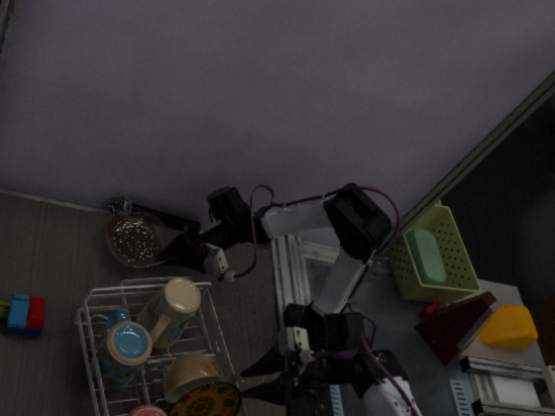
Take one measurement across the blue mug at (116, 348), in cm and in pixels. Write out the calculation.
Actual span ≈ 9.3 cm
Opposite edges: (99, 343), (146, 359)
Apparent span = √((146 - 99)² + (359 - 343)²) = 50 px
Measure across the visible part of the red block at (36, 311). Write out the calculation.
Actual span ≈ 6.3 cm
Opposite edges: (34, 329), (38, 298)
Apparent span = √((38 - 34)² + (329 - 298)²) = 31 px
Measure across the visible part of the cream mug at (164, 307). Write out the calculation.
Actual span ≈ 8.2 cm
Opposite edges: (153, 297), (185, 326)
Apparent span = √((185 - 153)² + (326 - 297)²) = 43 px
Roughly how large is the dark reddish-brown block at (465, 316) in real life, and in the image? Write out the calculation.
Actual span ≈ 21.0 cm
Opposite edges: (428, 347), (493, 295)
Apparent span = √((493 - 428)² + (347 - 295)²) = 83 px
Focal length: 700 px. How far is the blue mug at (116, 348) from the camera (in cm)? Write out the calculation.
Distance from the camera = focal length · actual span / apparent span = 700 · 9.3 / 50 = 130.2 cm
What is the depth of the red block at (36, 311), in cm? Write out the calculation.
Distance from the camera = focal length · actual span / apparent span = 700 · 6.3 / 31 = 142.3 cm
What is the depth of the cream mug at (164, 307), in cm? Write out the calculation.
Distance from the camera = focal length · actual span / apparent span = 700 · 8.2 / 43 = 133.5 cm
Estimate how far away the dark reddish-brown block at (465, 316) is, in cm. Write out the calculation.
Distance from the camera = focal length · actual span / apparent span = 700 · 21.0 / 83 = 177.1 cm
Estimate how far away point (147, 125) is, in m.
1.440
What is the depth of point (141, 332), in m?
1.256
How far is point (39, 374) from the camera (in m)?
1.298
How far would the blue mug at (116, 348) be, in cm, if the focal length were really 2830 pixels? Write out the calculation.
Distance from the camera = focal length · actual span / apparent span = 2830 · 9.3 / 50 = 526.4 cm
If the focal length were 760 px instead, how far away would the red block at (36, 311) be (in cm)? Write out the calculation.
Distance from the camera = focal length · actual span / apparent span = 760 · 6.3 / 31 = 154.5 cm
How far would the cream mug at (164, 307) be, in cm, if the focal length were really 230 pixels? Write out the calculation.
Distance from the camera = focal length · actual span / apparent span = 230 · 8.2 / 43 = 43.9 cm
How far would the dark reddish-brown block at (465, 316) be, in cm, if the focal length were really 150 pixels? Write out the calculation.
Distance from the camera = focal length · actual span / apparent span = 150 · 21.0 / 83 = 38.0 cm
